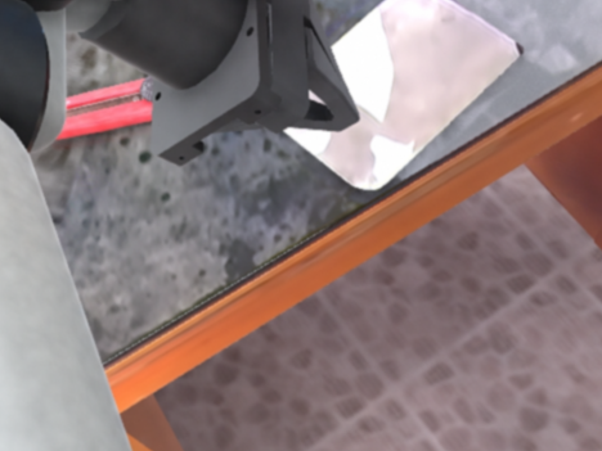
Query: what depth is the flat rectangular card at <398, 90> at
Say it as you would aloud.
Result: Fifty-three centimetres.
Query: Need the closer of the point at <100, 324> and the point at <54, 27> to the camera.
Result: The point at <54, 27>.
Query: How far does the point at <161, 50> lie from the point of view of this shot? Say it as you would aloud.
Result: Thirty-one centimetres.
